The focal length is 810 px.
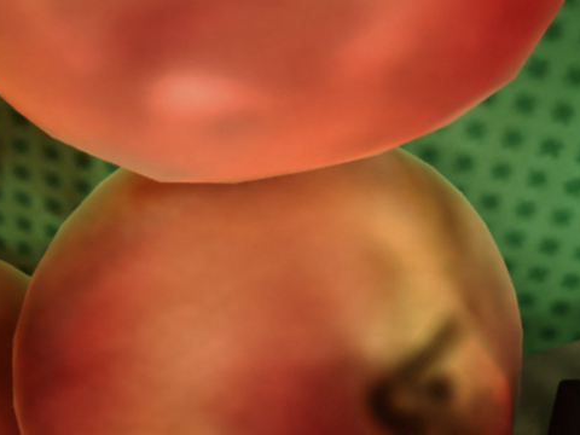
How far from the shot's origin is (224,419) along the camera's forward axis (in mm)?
94

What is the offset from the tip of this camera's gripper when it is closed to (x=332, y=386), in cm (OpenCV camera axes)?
(1.1, -0.8, -1.9)

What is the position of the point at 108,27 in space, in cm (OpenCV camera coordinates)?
(-1.5, -1.6, 6.6)

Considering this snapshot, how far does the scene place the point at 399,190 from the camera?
105 millimetres

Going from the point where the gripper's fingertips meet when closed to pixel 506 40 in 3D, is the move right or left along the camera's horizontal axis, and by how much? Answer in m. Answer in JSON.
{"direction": "right", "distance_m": 0.026}

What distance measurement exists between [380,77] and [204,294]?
0.036 meters

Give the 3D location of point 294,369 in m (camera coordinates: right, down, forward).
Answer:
(0.000, 0.018, 0.095)

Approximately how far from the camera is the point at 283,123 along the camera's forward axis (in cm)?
7.6

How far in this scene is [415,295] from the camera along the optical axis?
10.1 cm

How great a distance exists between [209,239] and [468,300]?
0.114 feet

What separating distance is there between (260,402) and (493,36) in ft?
0.158

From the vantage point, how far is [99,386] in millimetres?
97

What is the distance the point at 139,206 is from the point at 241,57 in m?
0.039

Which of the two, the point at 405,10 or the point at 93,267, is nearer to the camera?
the point at 405,10

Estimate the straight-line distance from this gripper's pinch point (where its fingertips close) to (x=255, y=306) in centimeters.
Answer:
2.9

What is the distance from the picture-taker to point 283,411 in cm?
9.5

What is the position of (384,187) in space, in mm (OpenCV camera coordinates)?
(12, -4, 104)

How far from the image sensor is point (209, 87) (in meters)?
0.072

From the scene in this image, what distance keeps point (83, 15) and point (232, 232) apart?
37 mm

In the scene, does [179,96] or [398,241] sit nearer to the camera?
[179,96]

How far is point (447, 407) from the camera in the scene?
105 mm

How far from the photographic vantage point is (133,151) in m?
0.080

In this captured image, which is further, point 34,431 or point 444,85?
point 34,431
